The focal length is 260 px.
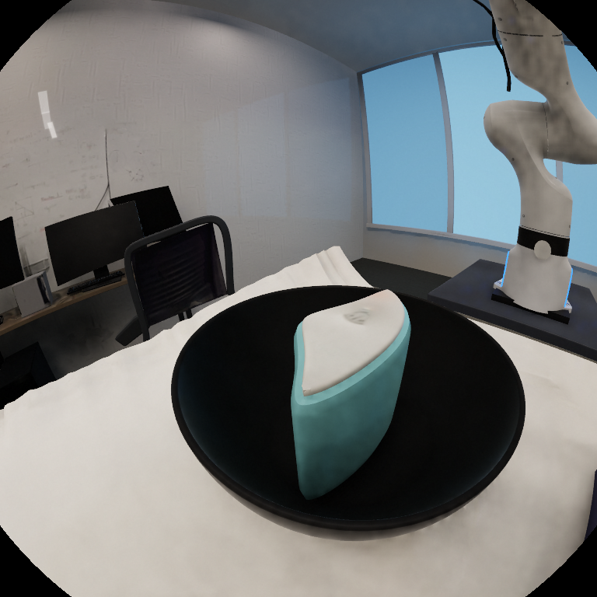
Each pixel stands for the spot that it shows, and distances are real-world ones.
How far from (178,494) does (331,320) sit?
131mm

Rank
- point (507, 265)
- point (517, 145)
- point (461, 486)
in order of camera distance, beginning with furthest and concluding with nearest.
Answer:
point (507, 265)
point (517, 145)
point (461, 486)

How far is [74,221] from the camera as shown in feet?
3.467

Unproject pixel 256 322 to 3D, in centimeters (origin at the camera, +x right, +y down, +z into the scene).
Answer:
(-2.9, 1.6, 17.4)

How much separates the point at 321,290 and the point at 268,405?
9.1cm

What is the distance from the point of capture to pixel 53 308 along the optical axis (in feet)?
3.086

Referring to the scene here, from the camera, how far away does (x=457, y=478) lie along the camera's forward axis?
0.081m

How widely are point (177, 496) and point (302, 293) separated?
16.0cm

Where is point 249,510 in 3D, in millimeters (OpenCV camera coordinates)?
(-26, 110, 101)

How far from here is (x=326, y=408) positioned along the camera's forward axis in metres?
0.075

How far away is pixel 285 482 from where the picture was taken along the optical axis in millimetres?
113

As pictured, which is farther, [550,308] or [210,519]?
[550,308]

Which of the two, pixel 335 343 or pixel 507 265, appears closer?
pixel 335 343

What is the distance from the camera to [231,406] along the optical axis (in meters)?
0.139

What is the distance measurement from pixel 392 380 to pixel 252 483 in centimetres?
7.8

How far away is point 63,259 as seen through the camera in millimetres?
1071

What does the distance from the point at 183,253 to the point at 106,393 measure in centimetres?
83.3

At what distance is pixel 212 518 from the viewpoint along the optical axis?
0.309 feet

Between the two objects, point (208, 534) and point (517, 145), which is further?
point (517, 145)

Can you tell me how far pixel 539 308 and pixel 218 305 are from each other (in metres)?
0.519

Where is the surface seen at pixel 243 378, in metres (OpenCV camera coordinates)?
(-0.035, 0.052, 0.159)

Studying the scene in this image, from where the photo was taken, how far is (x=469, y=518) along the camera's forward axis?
0.076 m

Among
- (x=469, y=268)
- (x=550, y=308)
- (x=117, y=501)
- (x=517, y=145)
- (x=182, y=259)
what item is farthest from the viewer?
(x=182, y=259)
